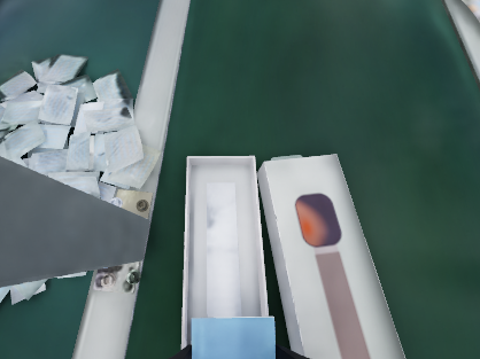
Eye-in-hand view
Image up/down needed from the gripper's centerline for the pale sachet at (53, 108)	up
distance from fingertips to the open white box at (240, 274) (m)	0.06
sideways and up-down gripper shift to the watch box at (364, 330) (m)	0.10 to the right, 0.01 up
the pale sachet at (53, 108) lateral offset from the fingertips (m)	0.20 to the left
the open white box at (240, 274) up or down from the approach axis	up
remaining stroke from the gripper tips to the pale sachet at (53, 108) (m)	0.07
